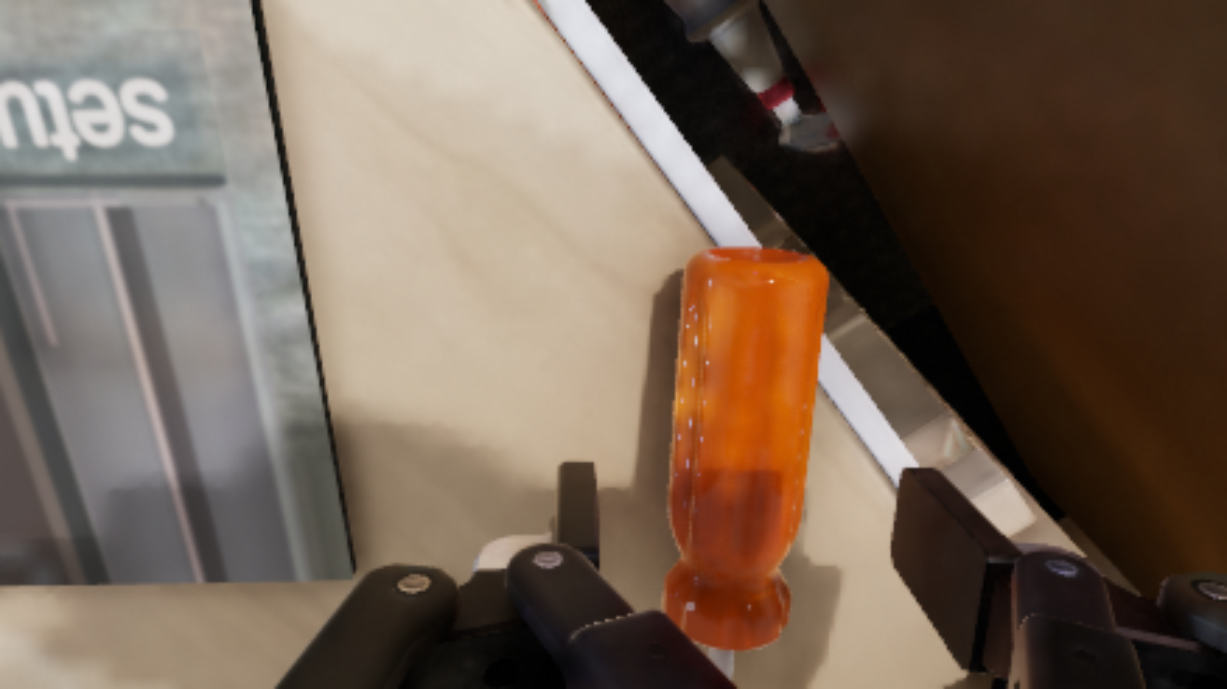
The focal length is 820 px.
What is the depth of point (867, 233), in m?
0.89
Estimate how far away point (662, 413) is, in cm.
19.8
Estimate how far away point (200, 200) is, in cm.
17.0
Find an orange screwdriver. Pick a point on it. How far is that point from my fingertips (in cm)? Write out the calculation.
Where the fingertips would meet: at (741, 498), depth ≈ 16.8 cm
Orange screwdriver: at (712, 480), depth ≈ 16.8 cm
Forward = object depth − fingertip depth = 16.8 − 16.8 = 0.0 cm
Right of the fingertips ≈ -0.6 cm
Down from the fingertips ≈ -0.3 cm
Total distance = √(forward² + right² + down²) = √(0.0² + (-0.6)² + (-0.3)²) = 0.7 cm
